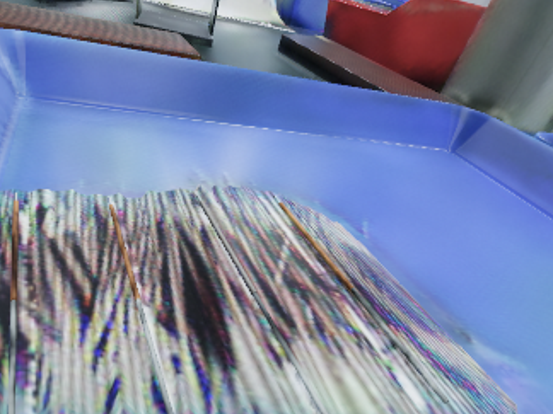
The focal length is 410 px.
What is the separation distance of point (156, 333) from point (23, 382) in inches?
1.23

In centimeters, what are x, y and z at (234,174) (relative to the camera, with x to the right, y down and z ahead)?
(-2.4, -1.5, 21.7)

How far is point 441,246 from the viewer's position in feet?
0.70

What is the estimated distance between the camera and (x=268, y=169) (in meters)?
0.23

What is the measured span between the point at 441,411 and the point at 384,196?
0.540 ft

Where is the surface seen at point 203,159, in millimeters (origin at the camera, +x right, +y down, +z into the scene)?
(-41, -24, 223)

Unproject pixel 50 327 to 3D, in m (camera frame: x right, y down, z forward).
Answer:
(-0.053, 0.028, 0.085)

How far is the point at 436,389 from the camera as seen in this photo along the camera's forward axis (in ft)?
0.31

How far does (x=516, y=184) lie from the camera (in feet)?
1.04

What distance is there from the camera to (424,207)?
0.823 ft

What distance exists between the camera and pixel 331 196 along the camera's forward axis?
227mm

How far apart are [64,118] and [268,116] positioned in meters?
0.13

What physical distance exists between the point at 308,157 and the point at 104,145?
122 millimetres

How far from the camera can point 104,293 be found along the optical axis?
99 mm

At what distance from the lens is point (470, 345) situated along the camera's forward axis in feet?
0.50

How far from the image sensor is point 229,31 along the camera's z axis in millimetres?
624

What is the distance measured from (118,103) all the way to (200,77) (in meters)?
0.06
